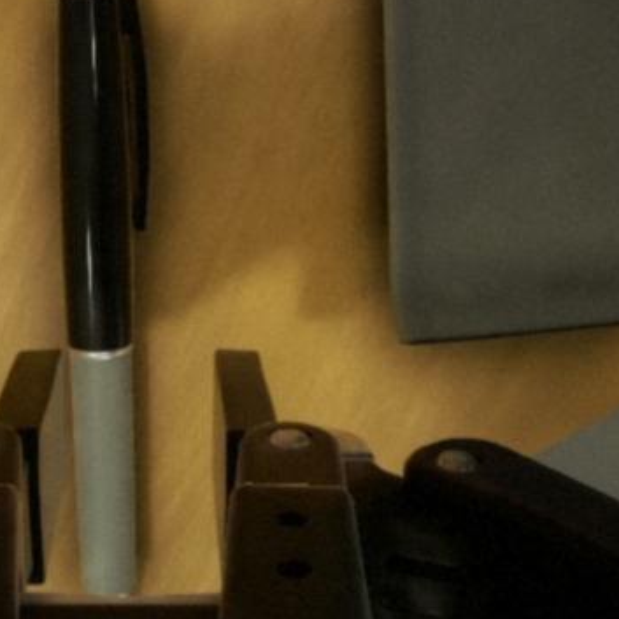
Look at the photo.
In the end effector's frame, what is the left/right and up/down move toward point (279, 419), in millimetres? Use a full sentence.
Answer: It's 28 millimetres right and 19 millimetres down in the gripper's frame.
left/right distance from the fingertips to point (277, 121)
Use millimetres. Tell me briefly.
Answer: 26 millimetres right or so.
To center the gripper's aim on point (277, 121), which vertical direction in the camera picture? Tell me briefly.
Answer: Should be up.
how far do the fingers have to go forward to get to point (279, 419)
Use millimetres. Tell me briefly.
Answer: About 44 millimetres.
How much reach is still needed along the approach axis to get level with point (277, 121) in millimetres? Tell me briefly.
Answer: About 43 millimetres.
